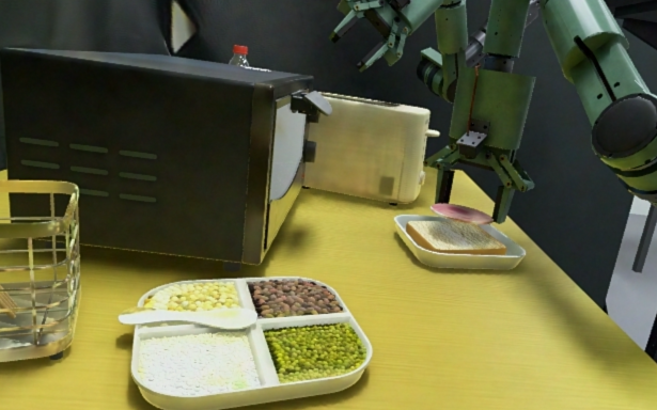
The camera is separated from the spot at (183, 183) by 48.7 cm.
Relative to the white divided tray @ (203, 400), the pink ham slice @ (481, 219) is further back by 31.1 cm.
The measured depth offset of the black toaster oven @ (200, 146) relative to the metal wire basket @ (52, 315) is 6.8 cm.
